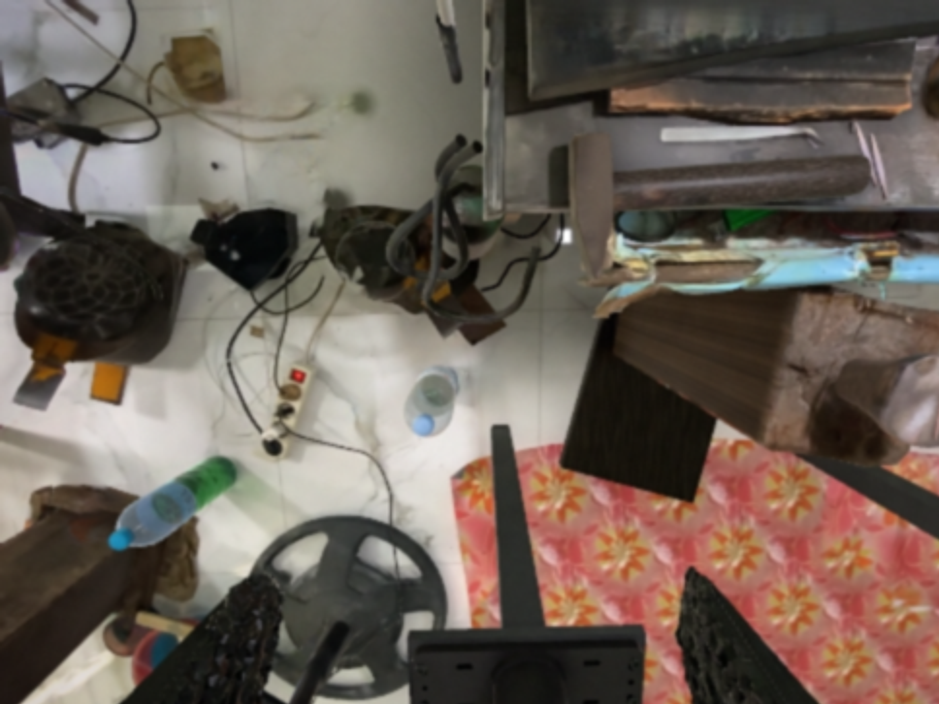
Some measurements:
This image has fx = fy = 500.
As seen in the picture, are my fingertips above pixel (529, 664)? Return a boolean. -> True
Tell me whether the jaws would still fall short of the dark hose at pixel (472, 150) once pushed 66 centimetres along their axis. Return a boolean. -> False
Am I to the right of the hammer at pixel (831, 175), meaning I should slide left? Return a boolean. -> False
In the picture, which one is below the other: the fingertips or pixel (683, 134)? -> The fingertips
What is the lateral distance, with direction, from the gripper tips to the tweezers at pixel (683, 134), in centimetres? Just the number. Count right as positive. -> 14.5
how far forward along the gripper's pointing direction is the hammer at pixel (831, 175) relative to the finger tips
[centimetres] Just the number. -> 31.2
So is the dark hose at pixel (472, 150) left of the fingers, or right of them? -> left
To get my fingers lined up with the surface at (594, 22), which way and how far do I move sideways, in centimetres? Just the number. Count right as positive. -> 6.7
